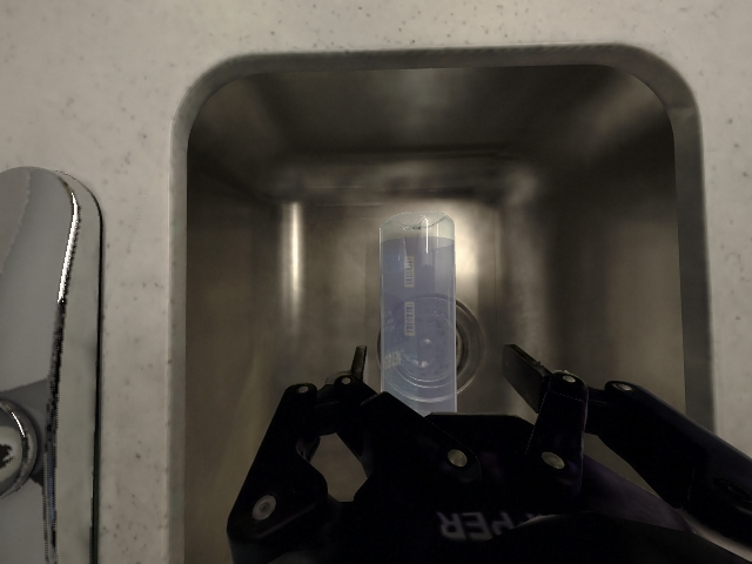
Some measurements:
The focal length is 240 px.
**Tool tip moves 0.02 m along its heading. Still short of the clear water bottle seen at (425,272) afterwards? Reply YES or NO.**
YES

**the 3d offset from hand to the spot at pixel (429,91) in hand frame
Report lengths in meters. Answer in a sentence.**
Go 0.003 m left, 0.172 m up and 0.025 m forward.

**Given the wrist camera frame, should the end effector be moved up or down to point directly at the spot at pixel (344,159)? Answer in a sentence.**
Go up to aim at the spot at pixel (344,159).

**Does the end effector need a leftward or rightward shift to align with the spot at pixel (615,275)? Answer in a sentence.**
I'd say right.

